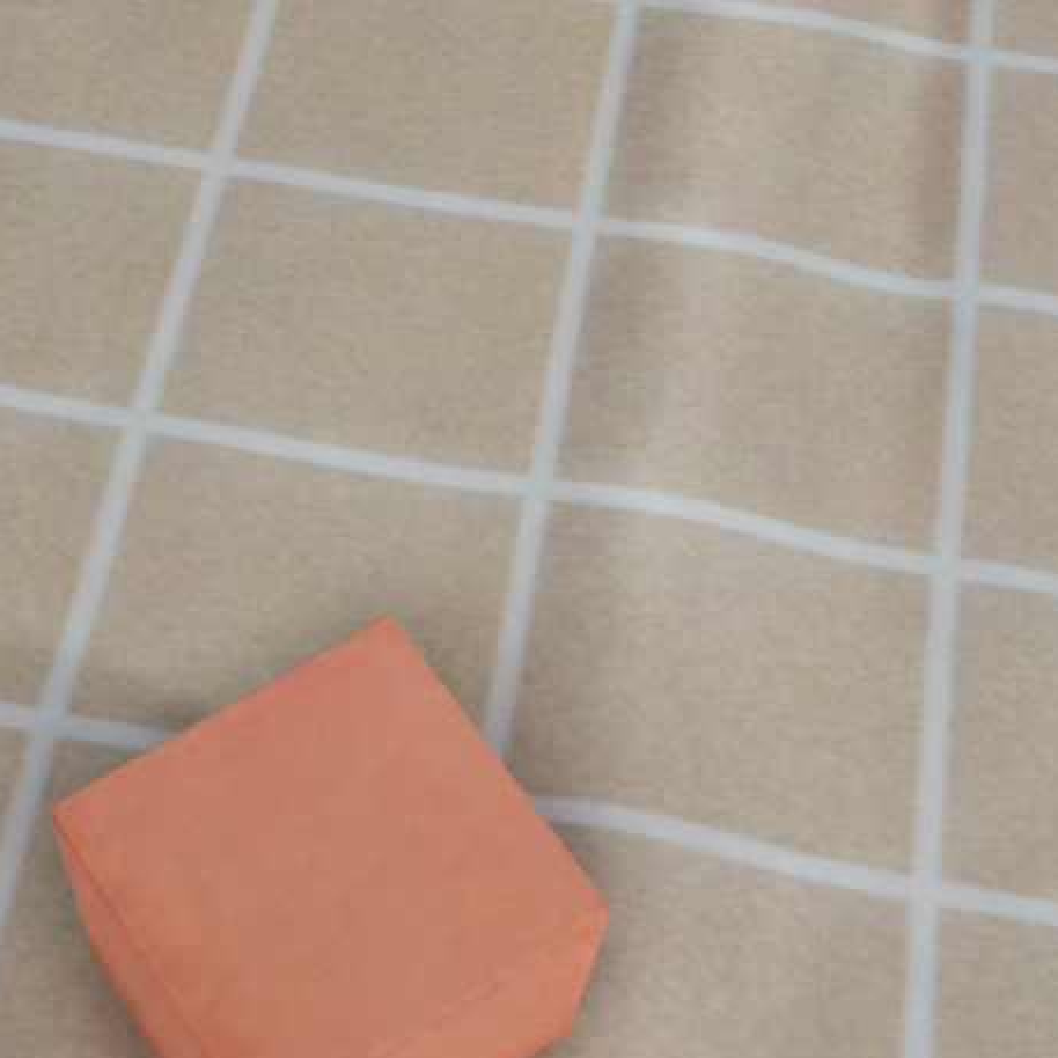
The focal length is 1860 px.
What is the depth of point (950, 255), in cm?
23.1
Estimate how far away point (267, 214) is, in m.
0.229
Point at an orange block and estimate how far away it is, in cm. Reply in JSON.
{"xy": [399, 922], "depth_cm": 15.3}
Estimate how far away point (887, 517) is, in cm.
21.4
